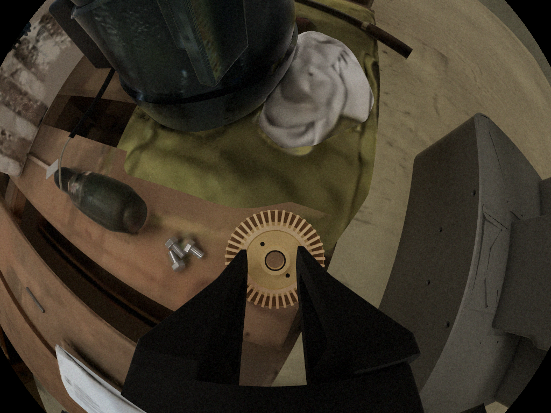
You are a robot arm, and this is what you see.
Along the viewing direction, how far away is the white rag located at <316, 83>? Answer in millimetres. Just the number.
116
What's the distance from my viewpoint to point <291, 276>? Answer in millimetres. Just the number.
122
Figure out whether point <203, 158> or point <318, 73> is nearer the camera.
point <318, 73>
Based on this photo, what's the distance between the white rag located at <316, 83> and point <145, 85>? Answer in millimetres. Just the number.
102
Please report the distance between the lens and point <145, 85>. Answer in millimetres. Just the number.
90
